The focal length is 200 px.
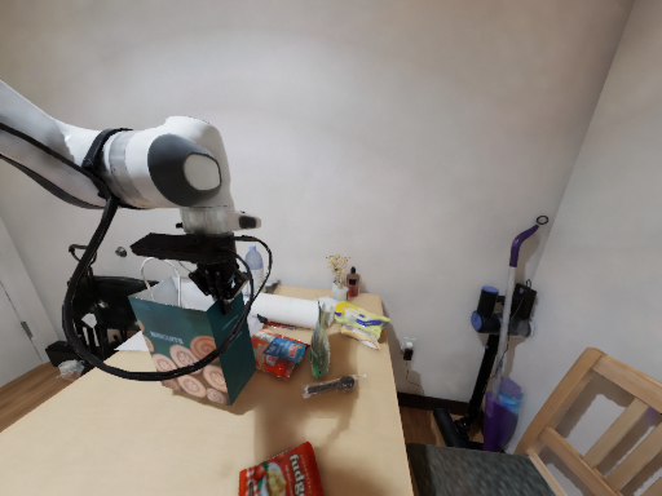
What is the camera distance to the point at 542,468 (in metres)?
0.669

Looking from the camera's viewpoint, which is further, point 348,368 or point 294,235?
point 294,235

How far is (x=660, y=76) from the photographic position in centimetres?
57.3

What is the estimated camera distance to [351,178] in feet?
3.009

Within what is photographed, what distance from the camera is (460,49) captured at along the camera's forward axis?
0.733 metres

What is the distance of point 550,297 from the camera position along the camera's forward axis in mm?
849

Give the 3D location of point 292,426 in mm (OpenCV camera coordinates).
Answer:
(-90, 422, 476)

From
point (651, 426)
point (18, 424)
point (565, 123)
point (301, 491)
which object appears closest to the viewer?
point (301, 491)

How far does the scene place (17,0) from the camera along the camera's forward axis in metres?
0.891

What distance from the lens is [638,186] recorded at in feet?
1.979

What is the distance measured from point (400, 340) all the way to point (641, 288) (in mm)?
852

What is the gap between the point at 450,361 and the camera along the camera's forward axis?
113.0cm

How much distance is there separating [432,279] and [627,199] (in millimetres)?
640

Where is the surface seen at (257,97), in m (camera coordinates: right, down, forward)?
(-0.315, -0.650, 0.871)

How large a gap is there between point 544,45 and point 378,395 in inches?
50.03

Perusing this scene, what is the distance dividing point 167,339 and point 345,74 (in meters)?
1.050

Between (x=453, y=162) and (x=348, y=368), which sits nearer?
(x=348, y=368)
